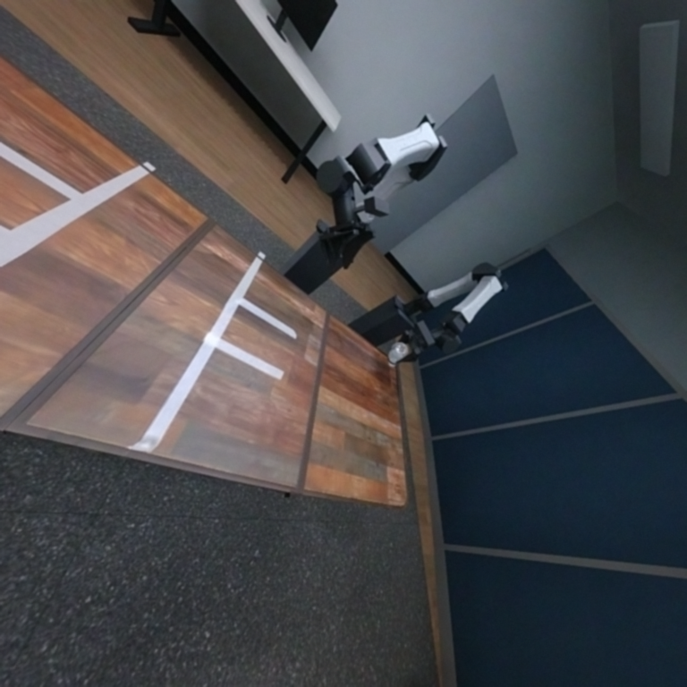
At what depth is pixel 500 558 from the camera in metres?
1.572

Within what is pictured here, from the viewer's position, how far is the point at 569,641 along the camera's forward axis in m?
1.219

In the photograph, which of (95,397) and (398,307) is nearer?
(95,397)

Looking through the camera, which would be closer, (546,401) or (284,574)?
(284,574)

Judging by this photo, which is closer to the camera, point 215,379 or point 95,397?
point 95,397

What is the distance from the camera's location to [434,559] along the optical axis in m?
1.809

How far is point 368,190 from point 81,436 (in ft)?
2.283

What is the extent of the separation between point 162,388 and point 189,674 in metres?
1.047

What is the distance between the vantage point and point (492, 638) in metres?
1.388

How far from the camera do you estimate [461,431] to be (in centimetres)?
223.3

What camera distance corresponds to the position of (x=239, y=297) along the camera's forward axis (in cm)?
61.5

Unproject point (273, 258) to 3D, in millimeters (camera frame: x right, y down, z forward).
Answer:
(-571, -688, 1868)

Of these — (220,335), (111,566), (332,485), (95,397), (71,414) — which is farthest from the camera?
(111,566)

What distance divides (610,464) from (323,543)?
186.7 centimetres

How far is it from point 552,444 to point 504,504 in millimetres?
579

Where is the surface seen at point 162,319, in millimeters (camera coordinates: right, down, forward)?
(-362, -47, 459)

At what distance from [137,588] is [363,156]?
1.400 metres

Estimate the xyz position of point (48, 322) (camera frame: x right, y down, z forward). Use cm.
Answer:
(-44.4, -3.2, 34.6)

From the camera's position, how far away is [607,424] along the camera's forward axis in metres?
1.589

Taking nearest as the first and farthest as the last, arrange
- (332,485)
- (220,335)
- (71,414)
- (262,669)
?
(71,414)
(220,335)
(332,485)
(262,669)

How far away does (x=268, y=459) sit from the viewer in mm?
499

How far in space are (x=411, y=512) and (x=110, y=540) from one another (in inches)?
72.22

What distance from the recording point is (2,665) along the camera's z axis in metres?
0.548
